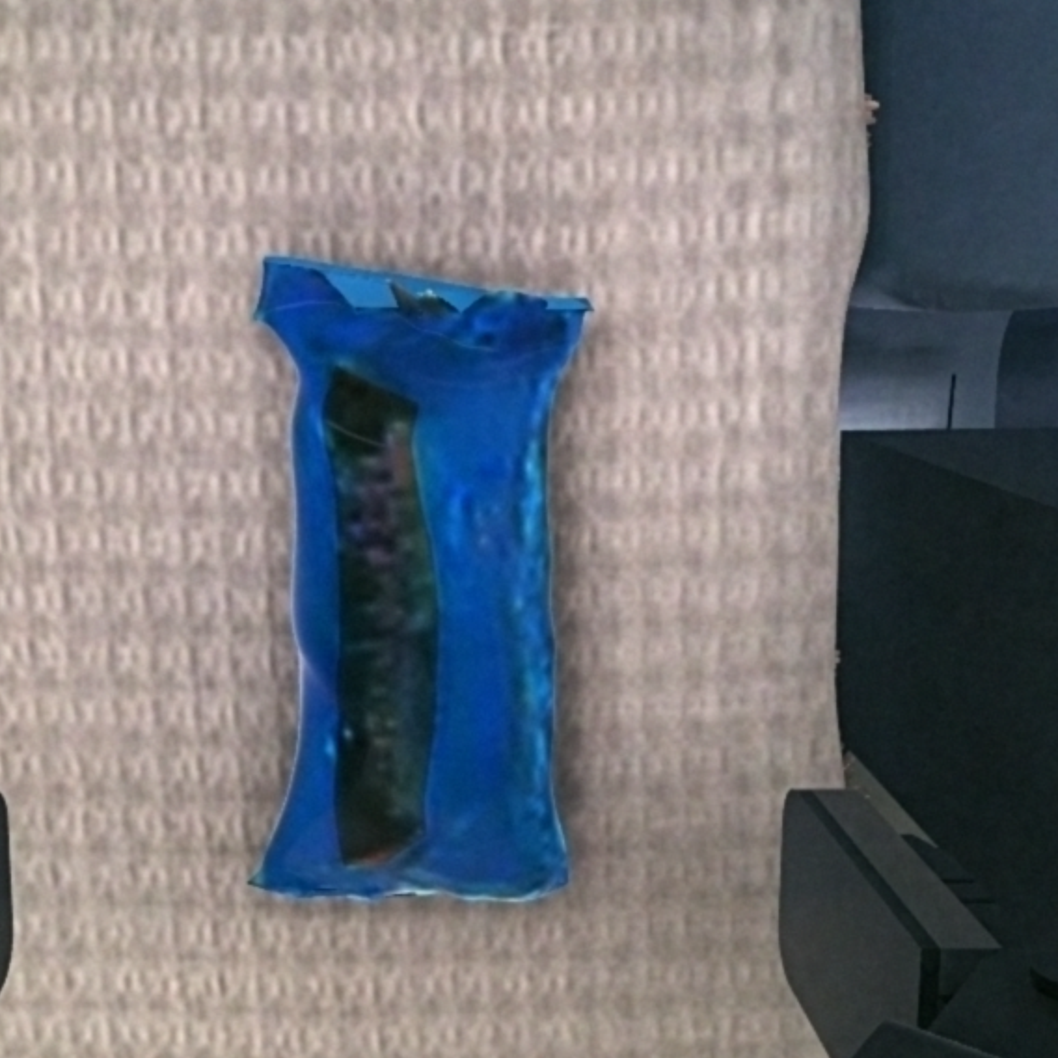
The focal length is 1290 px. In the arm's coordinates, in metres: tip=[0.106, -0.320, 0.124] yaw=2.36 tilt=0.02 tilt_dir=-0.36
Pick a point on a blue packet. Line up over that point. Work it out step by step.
Blue packet: pixel (440, 809)
Going straight down, the gripper lands at: (404, 660)
Offset right in the picture ≈ 0.006 m
Offset up in the picture ≈ -0.028 m
Picture right, in the arm's axes = (cos(yaw), sin(yaw)) = (cos(2.36), sin(2.36)) = (-0.710, 0.704)
Picture up, in the arm's axes = (-sin(yaw), cos(yaw)) = (-0.704, -0.710)
Move = offset right · picture right + offset up · picture up = 0.006 · (-0.710, 0.704) + (-0.028) · (-0.704, -0.710) = (0.015, 0.024) m
New position = tip + move = (0.106, -0.320) + (0.015, 0.024) = (0.121, -0.296) m
Distance to move = √(0.015² + 0.024²) = 0.028 m
Lined up to begin with (within 0.02 m)? 0.028 ≥ 0.02, so no
